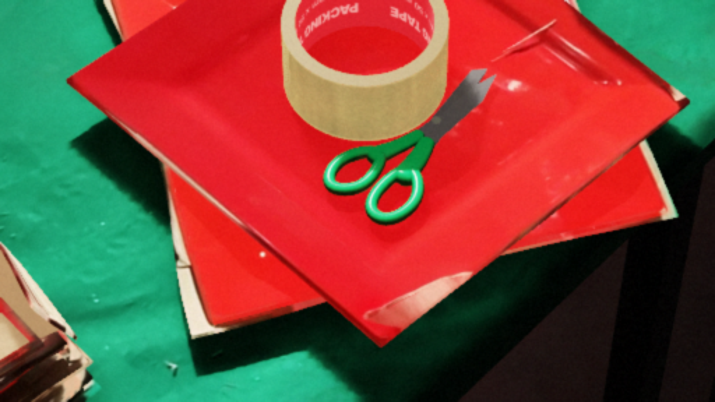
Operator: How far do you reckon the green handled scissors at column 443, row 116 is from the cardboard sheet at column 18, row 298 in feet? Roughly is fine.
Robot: 1 ft.
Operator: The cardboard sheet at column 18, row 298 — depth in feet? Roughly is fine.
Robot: 4 ft.
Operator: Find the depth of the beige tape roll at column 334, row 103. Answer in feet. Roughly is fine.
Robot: 4 ft.
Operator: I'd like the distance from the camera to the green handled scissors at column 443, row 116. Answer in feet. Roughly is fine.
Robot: 4 ft.
